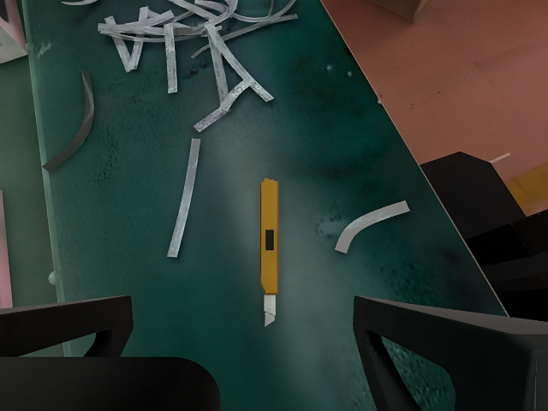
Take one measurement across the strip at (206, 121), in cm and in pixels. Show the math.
Physical size ≈ 3.6 cm
Edges: (196, 129), (224, 109)
Size in the image = √((224 - 196)² + (129 - 109)²) = 34 px
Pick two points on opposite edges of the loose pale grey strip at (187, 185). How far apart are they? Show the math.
Physical size ≈ 11.7 cm
Edges: (172, 256), (198, 138)
Size in the image = √((198 - 172)² + (256 - 138)²) = 121 px
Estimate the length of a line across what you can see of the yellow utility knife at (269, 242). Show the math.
Physical size ≈ 12.5 cm
Edges: (269, 179), (269, 323)
Size in the image = 323 - 179 = 144 px
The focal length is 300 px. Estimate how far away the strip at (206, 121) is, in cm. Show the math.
Depth = focal length × physical size / size in the image = 300 × 3.6 / 34 = 31.8 cm
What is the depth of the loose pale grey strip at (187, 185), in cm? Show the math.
Depth = focal length × physical size / size in the image = 300 × 11.7 / 121 = 29.0 cm
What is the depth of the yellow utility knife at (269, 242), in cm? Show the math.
Depth = focal length × physical size / size in the image = 300 × 12.5 / 144 = 26.0 cm
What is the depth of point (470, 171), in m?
0.826
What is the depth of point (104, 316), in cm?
9.7
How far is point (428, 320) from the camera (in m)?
0.064
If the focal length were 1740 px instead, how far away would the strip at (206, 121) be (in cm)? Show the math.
Depth = focal length × physical size / size in the image = 1740 × 3.6 / 34 = 184.2 cm
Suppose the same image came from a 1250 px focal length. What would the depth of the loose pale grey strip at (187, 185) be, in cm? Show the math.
Depth = focal length × physical size / size in the image = 1250 × 11.7 / 121 = 120.9 cm
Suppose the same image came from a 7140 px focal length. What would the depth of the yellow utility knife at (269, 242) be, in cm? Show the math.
Depth = focal length × physical size / size in the image = 7140 × 12.5 / 144 = 619.8 cm
